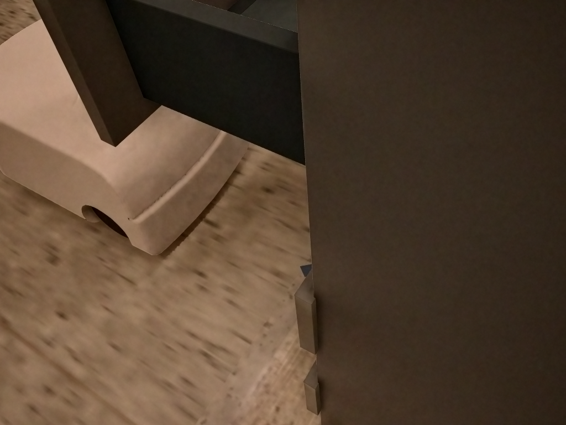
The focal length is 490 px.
[INFO] the rectangular block at [307, 304] camera range: 45.6 cm
[INFO] the spot at [234, 166]/the spot at [32, 129] farther from lens: the spot at [234, 166]
[INFO] the spot at [58, 74] camera depth: 100.1 cm
[INFO] the spot at [132, 190] depth value: 89.8 cm
